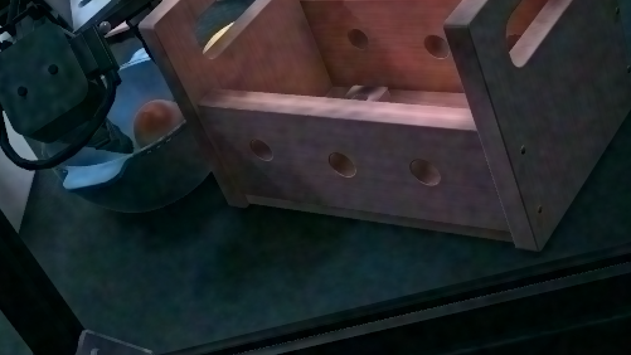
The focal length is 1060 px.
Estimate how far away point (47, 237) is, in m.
0.700
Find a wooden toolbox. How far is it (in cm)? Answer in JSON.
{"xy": [514, 115], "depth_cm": 47.6}
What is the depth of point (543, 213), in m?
0.511
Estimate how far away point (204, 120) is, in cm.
59.7
